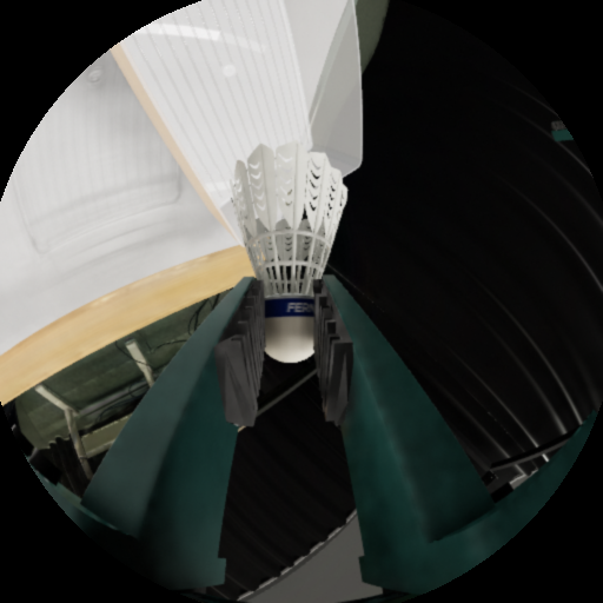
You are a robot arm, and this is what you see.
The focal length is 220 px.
Checking the spot at pixel (371, 94) against the white shuttlecock located at (284, 335), the farther from the camera turns out to be the spot at pixel (371, 94).
distance from the white shuttlecock located at (284, 335) to the spot at pixel (449, 345) is roughly 1.153 m
Of the spot at pixel (541, 337) and the spot at pixel (323, 176), the camera is closer to the spot at pixel (323, 176).
The vector from the spot at pixel (541, 337) to the spot at pixel (371, 94) has a length of 1.460 m.
The range from the camera to the spot at pixel (542, 254) is 0.489 m.
